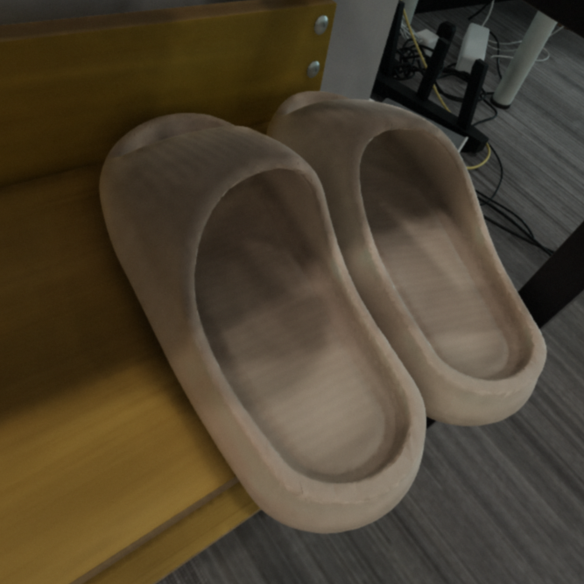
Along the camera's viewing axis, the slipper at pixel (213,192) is 0.209 m out.
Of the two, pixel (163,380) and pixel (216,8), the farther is pixel (216,8).
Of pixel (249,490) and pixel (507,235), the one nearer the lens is pixel (249,490).
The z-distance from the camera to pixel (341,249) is 0.268 m.
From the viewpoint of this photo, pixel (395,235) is 0.284 m away.
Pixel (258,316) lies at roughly 0.232 m from the camera.
